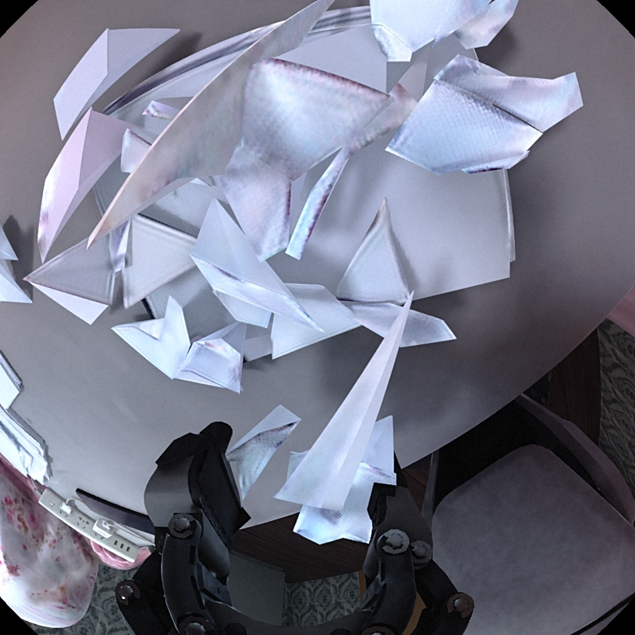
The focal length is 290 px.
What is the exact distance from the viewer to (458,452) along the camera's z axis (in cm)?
51.7

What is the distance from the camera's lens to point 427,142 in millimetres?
83

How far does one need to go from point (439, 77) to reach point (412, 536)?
163 mm

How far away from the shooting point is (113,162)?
0.11 meters

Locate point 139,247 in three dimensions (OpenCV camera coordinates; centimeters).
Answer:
(-8.5, -3.4, 11.9)

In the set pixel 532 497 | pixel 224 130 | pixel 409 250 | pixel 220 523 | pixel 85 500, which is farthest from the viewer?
pixel 85 500

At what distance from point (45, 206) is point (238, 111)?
11.9cm

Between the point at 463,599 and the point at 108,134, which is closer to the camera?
the point at 463,599

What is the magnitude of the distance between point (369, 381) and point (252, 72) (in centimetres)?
10.2

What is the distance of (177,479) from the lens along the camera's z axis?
0.07m

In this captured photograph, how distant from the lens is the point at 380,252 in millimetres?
131

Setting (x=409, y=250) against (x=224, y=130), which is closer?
(x=224, y=130)

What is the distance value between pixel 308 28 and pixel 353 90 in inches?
1.75

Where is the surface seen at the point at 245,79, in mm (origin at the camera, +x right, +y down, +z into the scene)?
(-21, -71, 64)

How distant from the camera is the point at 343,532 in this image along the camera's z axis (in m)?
0.12

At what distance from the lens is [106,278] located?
11.1cm

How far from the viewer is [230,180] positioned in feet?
0.28
